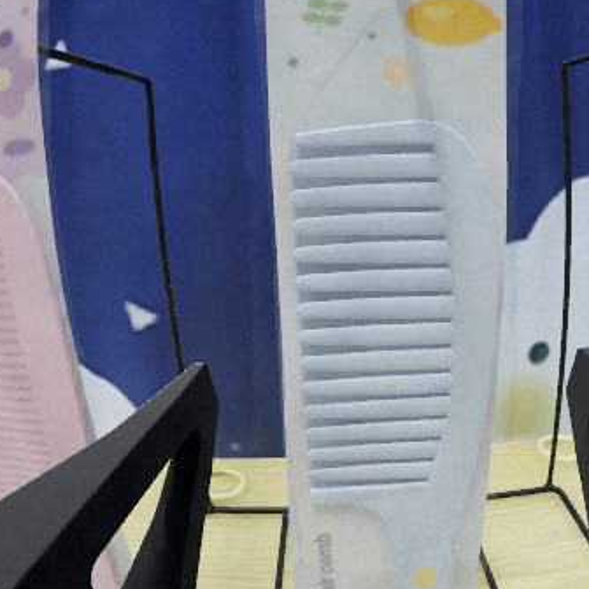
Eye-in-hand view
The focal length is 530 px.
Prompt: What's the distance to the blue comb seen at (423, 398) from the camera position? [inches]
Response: About 5.3 inches from the camera.

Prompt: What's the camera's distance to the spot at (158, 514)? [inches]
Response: 4.0 inches.

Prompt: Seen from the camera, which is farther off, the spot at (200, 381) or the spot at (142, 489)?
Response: Looks like the spot at (200, 381).

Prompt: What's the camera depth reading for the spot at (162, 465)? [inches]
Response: Estimated at 3.6 inches.

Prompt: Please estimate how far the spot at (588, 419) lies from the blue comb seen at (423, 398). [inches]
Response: About 1.9 inches apart.

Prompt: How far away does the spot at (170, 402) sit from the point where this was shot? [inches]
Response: It's about 3.8 inches away.

